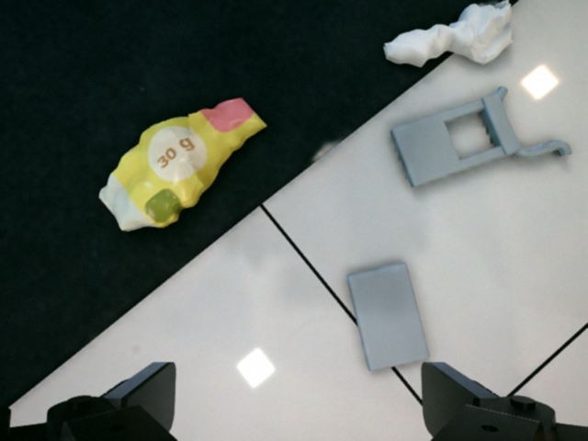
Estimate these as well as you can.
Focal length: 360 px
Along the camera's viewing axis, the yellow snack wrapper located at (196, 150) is 26.8 cm out.
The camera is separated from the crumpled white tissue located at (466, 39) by 28.3 cm.
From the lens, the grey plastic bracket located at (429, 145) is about 28.2 cm away.
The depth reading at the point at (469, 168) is 29.2 cm.
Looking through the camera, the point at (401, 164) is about 29.2 cm away.
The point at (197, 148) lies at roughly 26.8 cm from the camera.
